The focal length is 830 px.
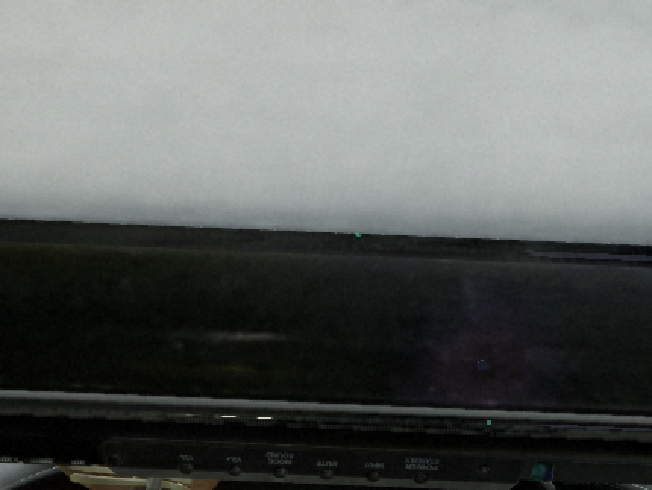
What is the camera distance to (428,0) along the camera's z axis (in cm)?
25.6

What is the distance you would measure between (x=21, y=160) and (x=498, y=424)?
17.6 centimetres

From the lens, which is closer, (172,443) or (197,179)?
(172,443)

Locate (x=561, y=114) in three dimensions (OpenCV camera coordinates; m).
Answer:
(0.076, -0.042, 0.268)

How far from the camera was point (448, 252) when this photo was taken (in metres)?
0.249

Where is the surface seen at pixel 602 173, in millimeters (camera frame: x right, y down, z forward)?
(92, -24, 275)

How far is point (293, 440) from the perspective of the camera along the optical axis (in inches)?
8.69

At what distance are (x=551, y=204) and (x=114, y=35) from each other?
0.499ft

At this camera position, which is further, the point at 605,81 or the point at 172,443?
the point at 605,81

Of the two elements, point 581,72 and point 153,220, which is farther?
point 153,220

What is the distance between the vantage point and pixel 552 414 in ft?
0.729

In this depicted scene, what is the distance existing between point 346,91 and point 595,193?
0.295ft

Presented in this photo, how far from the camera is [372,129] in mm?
272

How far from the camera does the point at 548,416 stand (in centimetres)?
22.1

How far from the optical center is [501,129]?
271 millimetres

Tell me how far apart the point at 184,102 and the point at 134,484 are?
5.31 inches

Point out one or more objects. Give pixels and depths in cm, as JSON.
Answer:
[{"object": "black soundbar", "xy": [26, 360], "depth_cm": 22.8}]

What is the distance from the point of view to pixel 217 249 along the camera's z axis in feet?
0.817
